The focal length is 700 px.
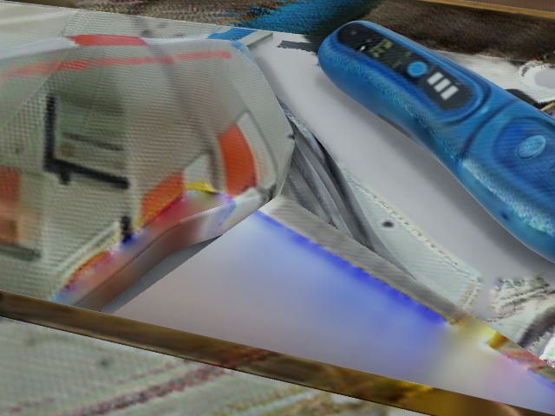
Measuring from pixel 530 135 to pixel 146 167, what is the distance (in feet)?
0.36

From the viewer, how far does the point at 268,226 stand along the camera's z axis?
0.20 metres

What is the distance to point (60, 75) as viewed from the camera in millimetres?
231

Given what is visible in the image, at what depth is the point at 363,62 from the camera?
0.745ft

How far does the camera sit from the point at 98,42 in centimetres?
24.6

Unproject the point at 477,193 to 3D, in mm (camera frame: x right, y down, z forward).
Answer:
(58, -4, 202)

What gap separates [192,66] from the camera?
9.56 inches

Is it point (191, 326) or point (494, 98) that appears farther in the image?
point (494, 98)

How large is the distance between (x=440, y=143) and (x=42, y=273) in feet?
0.39

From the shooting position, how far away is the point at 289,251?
0.19m

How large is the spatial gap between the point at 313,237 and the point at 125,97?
0.08 metres

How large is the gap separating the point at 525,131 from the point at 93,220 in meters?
0.12

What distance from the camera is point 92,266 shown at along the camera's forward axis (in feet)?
0.63

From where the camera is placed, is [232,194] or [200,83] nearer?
[232,194]

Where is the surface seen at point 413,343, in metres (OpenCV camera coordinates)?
(0.033, 0.033, 0.171)

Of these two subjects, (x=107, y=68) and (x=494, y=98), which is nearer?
(x=494, y=98)

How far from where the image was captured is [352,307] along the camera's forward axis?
17.8 cm

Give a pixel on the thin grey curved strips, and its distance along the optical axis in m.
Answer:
[326,159], 0.227 m
